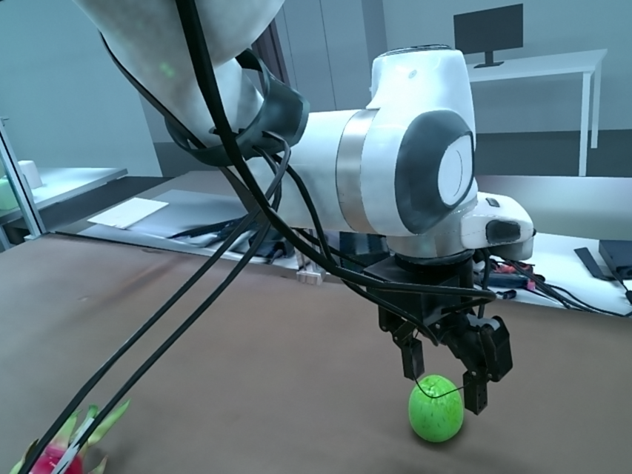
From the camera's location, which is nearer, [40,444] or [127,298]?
[40,444]

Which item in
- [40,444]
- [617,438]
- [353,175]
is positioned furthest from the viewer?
[617,438]

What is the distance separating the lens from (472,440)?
2.165 ft

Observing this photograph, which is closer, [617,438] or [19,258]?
[617,438]

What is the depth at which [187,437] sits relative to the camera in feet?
2.45

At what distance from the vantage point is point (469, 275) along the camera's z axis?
0.48 meters

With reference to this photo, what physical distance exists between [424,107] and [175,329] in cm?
83.6

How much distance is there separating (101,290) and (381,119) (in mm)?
1140

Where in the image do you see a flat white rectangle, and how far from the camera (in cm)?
[121, 215], 187.6 cm

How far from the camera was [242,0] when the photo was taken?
0.597ft

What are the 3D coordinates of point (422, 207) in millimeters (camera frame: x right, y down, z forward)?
(73, -20, 339)

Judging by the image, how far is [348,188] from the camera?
34.7cm

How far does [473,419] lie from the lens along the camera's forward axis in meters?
0.69

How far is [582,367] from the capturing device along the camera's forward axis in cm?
75.0

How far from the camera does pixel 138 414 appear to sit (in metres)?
0.81

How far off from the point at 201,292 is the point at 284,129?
92.1cm

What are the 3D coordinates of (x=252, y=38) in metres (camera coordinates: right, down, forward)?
(-0.028, -0.086, 0.213)

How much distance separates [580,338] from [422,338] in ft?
0.82
